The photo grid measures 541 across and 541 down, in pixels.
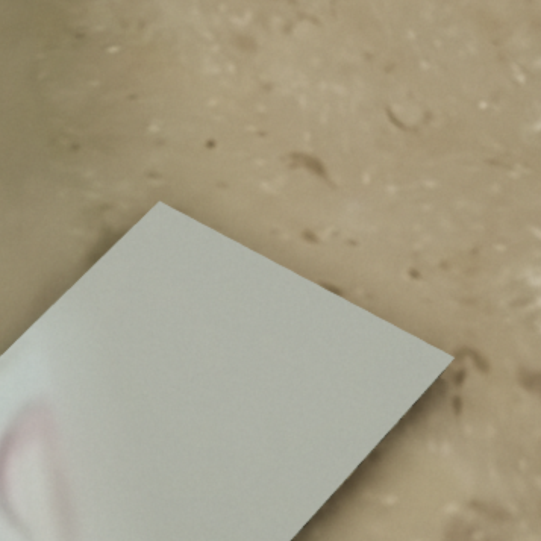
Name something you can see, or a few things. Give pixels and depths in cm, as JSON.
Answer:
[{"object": "grey rectangular slab", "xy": [144, 506], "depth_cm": 41.9}]

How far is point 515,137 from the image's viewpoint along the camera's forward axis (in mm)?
574

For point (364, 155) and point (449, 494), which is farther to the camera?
point (364, 155)

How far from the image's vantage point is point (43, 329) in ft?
1.468

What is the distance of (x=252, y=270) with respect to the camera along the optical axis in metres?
0.483

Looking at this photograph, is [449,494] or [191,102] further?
[191,102]

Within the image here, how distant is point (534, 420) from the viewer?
0.495 m

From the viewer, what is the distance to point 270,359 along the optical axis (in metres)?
0.463

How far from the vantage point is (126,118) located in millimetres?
531

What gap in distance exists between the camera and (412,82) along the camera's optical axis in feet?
1.898

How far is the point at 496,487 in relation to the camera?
475mm

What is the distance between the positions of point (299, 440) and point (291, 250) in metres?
0.098

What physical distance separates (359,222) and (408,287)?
0.121ft

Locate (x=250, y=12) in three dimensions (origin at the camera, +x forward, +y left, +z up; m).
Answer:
(0.580, 0.010, 0.123)

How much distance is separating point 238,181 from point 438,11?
153 mm

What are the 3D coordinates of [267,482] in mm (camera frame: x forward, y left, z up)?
(435, 1, -79)

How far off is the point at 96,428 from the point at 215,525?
5.7cm
